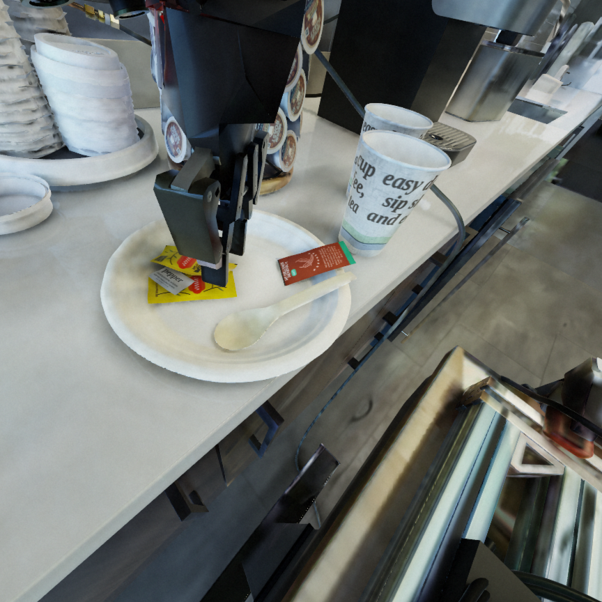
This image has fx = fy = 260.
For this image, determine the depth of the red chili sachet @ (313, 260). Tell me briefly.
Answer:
Close to 272 mm.
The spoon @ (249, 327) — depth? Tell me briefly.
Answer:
Looks like 220 mm.
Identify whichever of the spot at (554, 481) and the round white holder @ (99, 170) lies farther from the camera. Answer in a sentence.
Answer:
The round white holder @ (99, 170) is the farther one.
